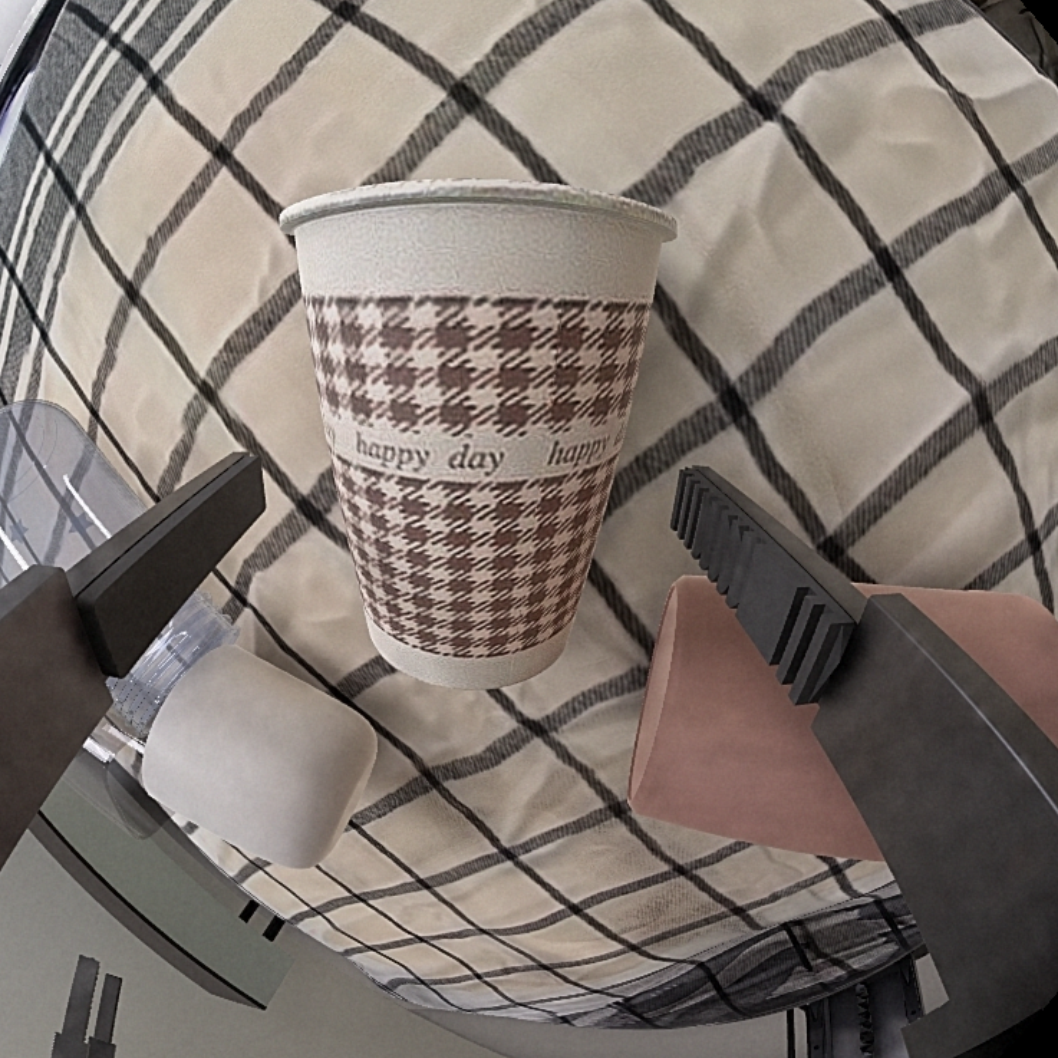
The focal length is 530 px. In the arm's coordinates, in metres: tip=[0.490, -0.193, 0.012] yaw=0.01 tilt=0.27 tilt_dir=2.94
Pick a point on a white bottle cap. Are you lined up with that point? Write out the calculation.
White bottle cap: at (231, 724)
Where the gripper would land: (510, 445)
Error right in the picture ≈ -0.071 m
Error up in the picture ≈ -0.080 m
Picture right, in the arm's axes = (cos(yaw), sin(yaw)) = (cos(0.01), sin(0.01)) = (1.000, 0.010)
Picture up, in the arm's axes = (-sin(yaw), cos(yaw)) = (-0.010, 1.000)
Move = error right · picture right + error up · picture up = -0.071 · (1.000, 0.010) + (-0.080) · (-0.010, 1.000) = (-0.070, -0.081) m
New position = tip + move = (0.490, -0.193) + (-0.070, -0.081) = (0.420, -0.274) m
Length of the move = √((-0.070)² + (-0.081)²) = 0.107 m
Lined up (within 0.02 m)? 0.107 ≥ 0.02, so no
